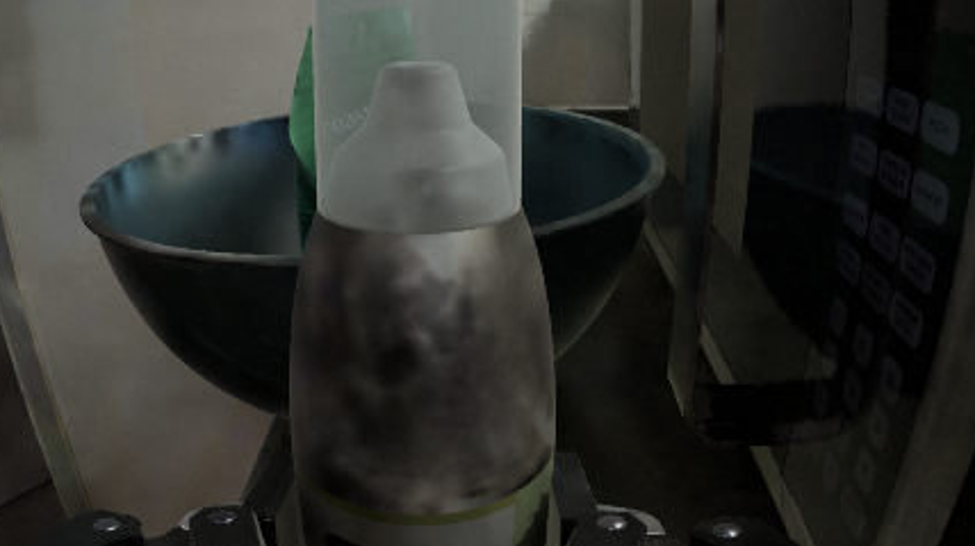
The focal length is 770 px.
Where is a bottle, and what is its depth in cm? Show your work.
Position in the image: (474, 442)
Opposite edges: (293, 293), (546, 293)
Apparent span = 546 - 293 = 253 px
Physical span: about 4.3 cm
Depth = focal length * physical span / apparent span = 770 * 4.3 / 253 = 13.1 cm
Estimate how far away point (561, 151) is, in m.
0.475
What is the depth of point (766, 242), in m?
0.276
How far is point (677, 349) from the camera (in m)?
0.268
